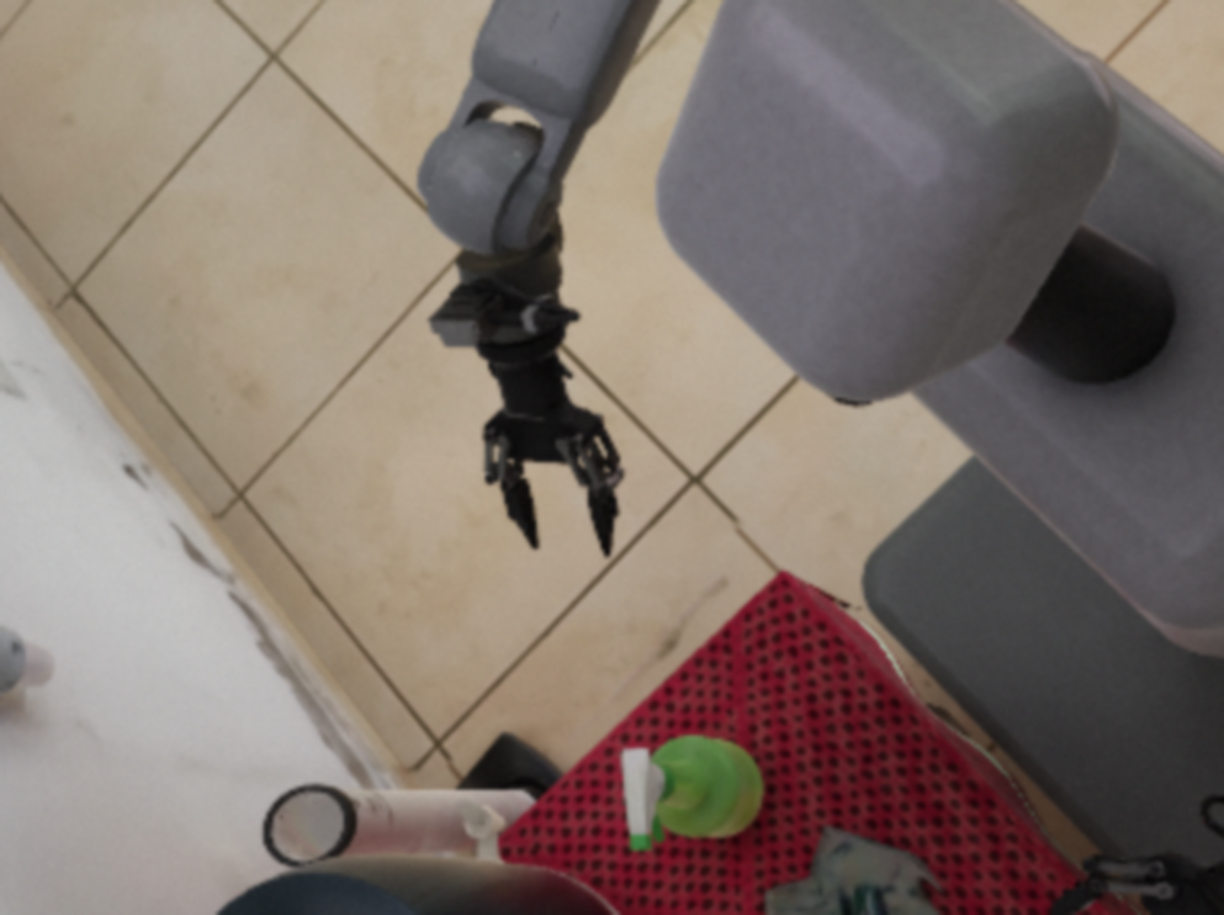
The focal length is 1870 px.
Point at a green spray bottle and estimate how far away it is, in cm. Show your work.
Position in the image: (727, 772)
Edges: (708, 739), (708, 837)
Size in the image = 837 - 739 = 98 px
Actual size ≈ 7.9 cm
Distance from the camera = focal length · actual size / size in the image = 1870 · 7.9 / 98 = 150.7 cm
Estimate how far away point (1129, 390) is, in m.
0.94
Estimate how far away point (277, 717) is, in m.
2.39
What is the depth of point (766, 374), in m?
2.46
